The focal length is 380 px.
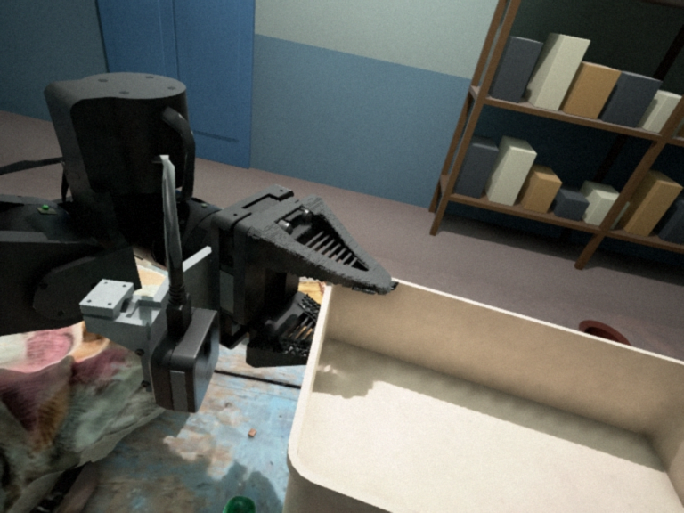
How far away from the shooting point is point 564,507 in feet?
0.601

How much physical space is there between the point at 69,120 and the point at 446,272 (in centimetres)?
181.3

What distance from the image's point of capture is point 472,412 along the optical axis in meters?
0.221

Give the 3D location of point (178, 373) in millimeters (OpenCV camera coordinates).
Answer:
(-76, 54, 176)

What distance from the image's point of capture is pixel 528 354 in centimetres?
22.2

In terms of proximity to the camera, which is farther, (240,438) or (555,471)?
(240,438)

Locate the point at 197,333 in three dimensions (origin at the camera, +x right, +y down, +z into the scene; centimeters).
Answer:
(-7.2, 3.9, 19.0)

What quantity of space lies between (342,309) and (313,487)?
126 mm

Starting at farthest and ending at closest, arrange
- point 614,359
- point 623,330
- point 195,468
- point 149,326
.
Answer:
1. point 623,330
2. point 195,468
3. point 614,359
4. point 149,326

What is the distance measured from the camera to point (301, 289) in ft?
1.708

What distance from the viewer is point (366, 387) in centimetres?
22.4

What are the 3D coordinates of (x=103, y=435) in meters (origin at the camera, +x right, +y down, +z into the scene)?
(-0.180, 0.136, 0.287)

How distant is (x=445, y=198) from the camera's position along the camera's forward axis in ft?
6.667

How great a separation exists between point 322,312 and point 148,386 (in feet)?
0.330

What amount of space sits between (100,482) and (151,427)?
2.16 inches

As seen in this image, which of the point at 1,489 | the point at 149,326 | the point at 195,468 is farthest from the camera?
the point at 195,468

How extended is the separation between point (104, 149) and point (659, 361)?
32.6 centimetres

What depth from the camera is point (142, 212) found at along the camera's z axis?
0.256 m

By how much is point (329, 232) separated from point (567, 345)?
150mm

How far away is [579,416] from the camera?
0.233 m

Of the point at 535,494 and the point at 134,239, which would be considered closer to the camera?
the point at 535,494

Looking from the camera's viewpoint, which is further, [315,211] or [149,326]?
[315,211]

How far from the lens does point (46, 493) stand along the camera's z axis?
0.886 ft
